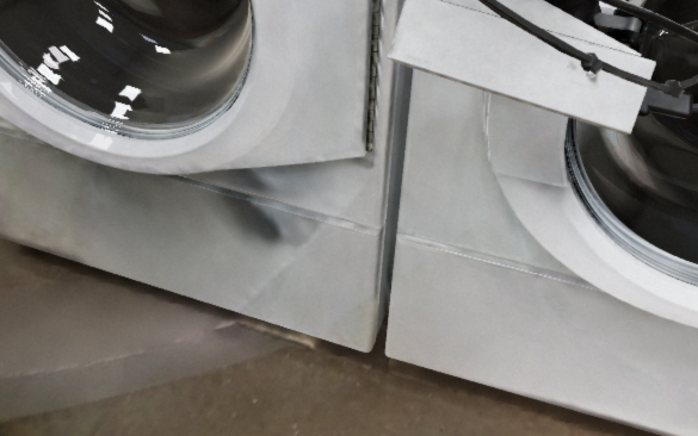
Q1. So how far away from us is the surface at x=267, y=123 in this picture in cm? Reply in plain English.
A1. It's 63.8 centimeters away.

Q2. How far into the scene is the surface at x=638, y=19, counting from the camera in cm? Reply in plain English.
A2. 36.8 centimeters from the camera.

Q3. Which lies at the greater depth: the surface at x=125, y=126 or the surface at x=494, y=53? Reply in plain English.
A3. The surface at x=125, y=126.

